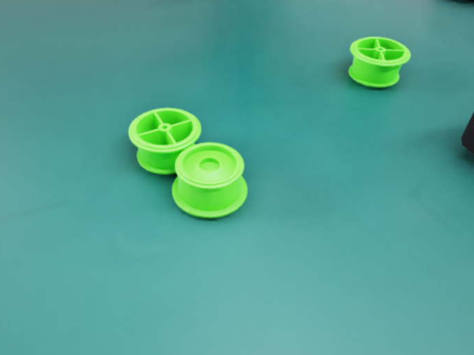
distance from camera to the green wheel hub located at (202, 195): 0.156 m
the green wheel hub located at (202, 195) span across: 0.027 m
